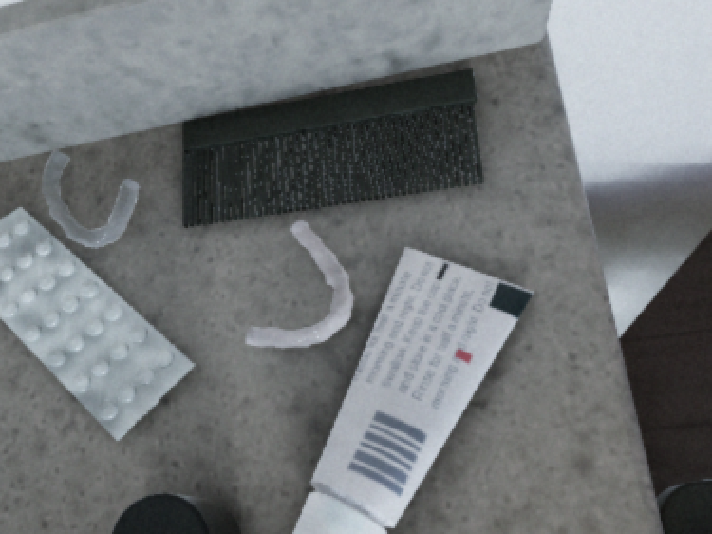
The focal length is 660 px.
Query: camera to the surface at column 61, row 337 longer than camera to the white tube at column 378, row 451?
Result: yep
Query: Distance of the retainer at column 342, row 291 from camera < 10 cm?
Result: nope
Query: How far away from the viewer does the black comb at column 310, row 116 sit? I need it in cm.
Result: About 34.4 cm.
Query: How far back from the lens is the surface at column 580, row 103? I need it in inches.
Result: 17.0 in, roughly.
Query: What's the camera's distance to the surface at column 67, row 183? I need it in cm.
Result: The surface at column 67, row 183 sits about 35.4 cm away.
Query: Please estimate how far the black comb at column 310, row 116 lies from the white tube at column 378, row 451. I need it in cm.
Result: About 17.7 cm apart.
